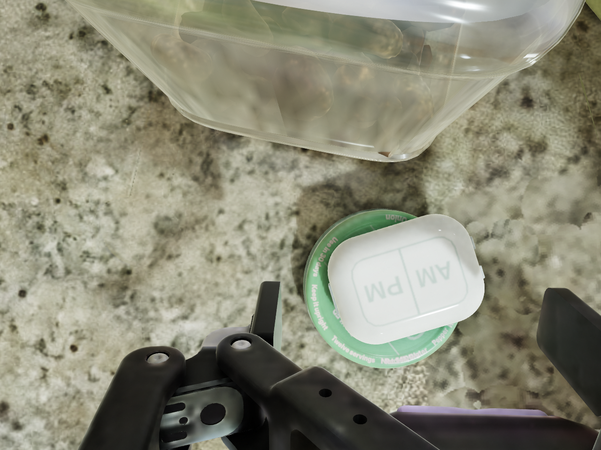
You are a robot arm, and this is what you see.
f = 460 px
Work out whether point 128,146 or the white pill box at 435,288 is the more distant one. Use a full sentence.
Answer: Comparing point 128,146 with the white pill box at 435,288, the object at greater depth is point 128,146.
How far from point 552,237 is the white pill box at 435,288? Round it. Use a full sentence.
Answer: The estimated distance from point 552,237 to the white pill box at 435,288 is 0.08 m.
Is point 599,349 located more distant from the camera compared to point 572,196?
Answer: No.
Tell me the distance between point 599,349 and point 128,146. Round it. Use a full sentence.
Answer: The segment joining point 599,349 and point 128,146 has a length of 0.21 m.
